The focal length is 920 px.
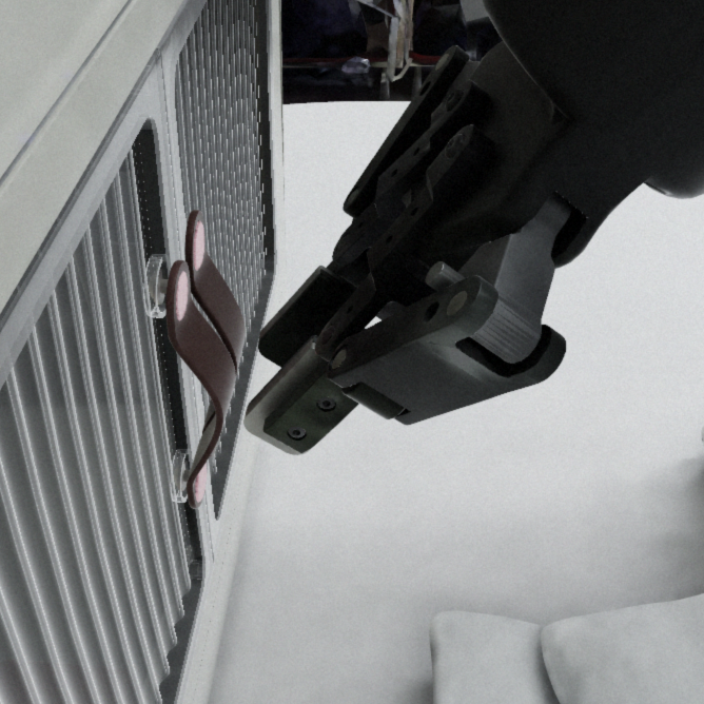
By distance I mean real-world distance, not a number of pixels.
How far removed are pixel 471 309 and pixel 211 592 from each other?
0.719ft

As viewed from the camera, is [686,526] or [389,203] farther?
[686,526]

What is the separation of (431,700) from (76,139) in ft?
0.905

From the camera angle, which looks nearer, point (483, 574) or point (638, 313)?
point (483, 574)

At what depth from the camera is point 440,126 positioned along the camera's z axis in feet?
0.759

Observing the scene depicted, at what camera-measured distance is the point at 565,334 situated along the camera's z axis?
1.793ft

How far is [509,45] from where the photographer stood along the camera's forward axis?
188 millimetres

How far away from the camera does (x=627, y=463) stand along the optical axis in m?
0.467

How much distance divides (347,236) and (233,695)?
0.658ft

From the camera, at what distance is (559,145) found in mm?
186

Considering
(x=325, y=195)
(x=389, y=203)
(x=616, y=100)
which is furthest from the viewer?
(x=325, y=195)

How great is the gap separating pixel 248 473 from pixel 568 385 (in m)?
0.192

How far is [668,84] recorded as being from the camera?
0.175m

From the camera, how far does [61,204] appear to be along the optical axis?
0.544 ft

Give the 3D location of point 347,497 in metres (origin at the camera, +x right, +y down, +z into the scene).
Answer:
(-0.002, 0.071, 0.444)

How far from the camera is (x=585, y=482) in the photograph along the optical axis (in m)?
0.456

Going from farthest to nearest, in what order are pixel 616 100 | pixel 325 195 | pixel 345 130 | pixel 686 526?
pixel 345 130
pixel 325 195
pixel 686 526
pixel 616 100

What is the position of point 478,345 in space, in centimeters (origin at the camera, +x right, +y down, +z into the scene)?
(2.8, -0.1, 19.9)

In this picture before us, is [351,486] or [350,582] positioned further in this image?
[351,486]

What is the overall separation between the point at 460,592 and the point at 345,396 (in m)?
0.193

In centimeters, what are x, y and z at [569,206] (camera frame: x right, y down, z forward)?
(4.7, -3.1, 19.6)

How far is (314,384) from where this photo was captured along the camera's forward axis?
0.241 metres

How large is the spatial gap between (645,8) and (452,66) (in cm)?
10.3
